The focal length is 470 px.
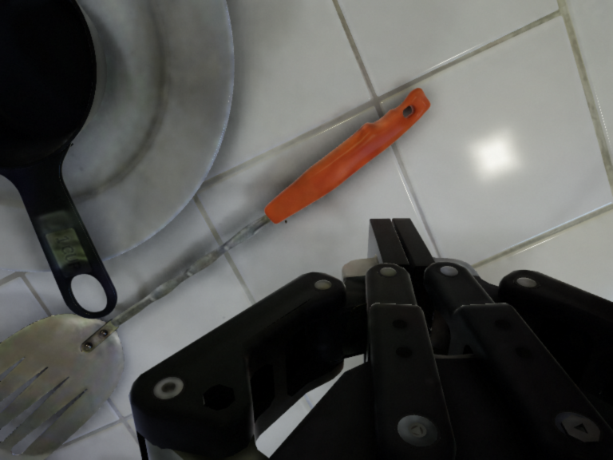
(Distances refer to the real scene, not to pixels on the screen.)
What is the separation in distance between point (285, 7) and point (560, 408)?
0.713 feet

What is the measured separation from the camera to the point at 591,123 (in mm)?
254

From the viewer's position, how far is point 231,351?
0.096m

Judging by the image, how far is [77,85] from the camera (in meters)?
0.233

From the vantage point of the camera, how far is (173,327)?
0.283m

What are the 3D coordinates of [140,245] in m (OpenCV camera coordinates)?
(-0.095, 0.009, 0.268)

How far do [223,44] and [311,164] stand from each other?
0.251 ft

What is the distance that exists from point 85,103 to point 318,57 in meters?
0.119

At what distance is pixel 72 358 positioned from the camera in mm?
272

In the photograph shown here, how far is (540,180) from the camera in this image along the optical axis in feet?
0.861

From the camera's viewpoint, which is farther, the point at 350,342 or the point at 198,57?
the point at 198,57

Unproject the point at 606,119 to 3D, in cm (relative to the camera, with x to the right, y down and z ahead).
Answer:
(16.2, -6.0, 25.4)

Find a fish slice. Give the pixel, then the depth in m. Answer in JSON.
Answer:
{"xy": [81, 339], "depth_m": 0.272}

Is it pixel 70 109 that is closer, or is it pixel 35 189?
pixel 35 189

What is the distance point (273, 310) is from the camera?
0.110 meters

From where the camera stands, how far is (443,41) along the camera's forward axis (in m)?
0.241

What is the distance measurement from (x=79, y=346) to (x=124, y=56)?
16.4 cm

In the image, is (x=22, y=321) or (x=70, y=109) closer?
(x=70, y=109)
